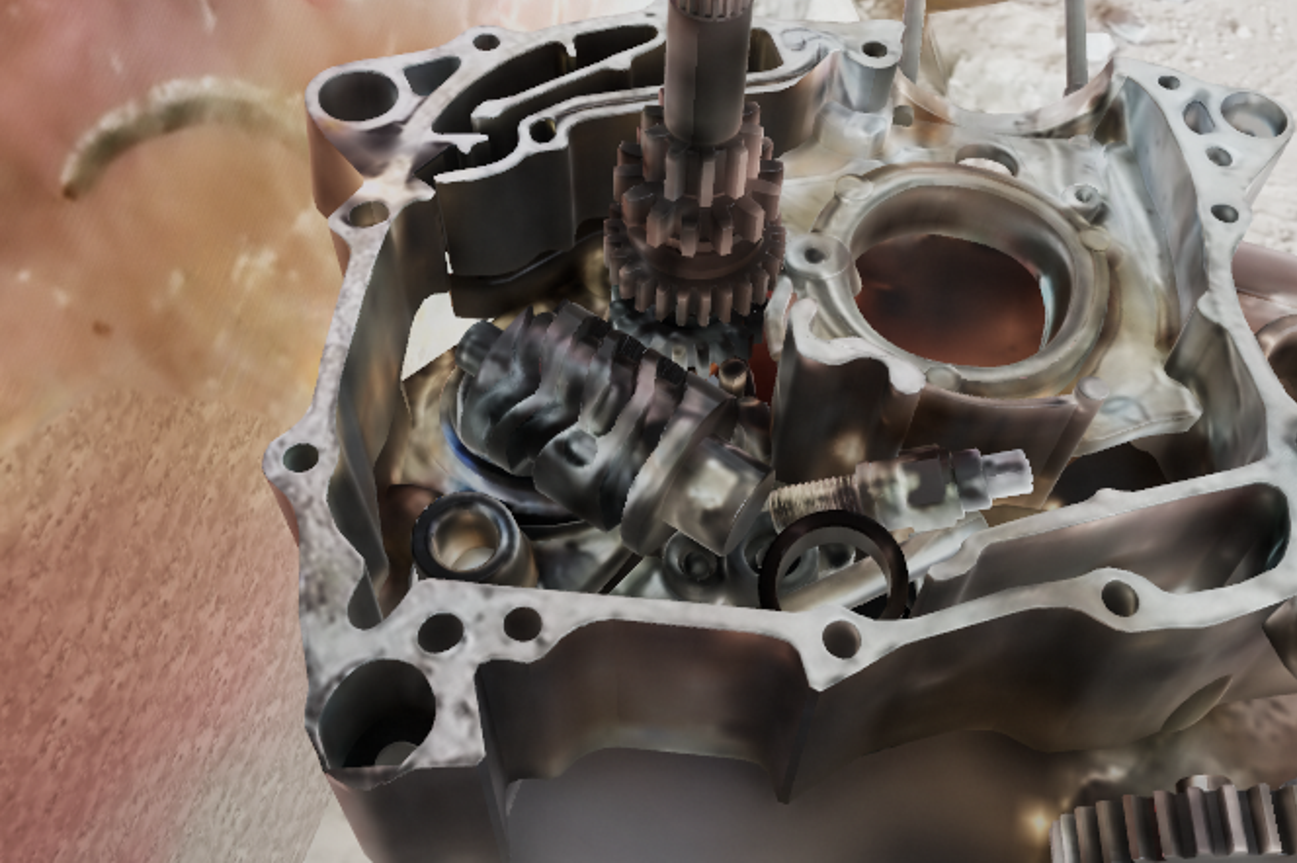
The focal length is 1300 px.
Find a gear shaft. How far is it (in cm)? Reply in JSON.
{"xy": [674, 174], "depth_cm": 28.1}
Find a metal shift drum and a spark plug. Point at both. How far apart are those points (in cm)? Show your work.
Metal shift drum: pixel (602, 442), depth ~ 27.2 cm
Spark plug: pixel (897, 485), depth ~ 28.2 cm
Gap in the image plane ~ 6.4 cm
Depth gap = 28.2 - 27.2 = 1.0 cm
Straight-line distance = sqrt(gap in the image plane**2 + depth gap**2) = sqrt(6.4**2 + 1.0**2) = 6.5 cm
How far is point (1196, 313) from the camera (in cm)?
29.8
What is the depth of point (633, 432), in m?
0.271
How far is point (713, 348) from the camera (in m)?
0.327
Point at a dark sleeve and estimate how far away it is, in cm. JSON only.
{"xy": [862, 534], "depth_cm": 26.9}
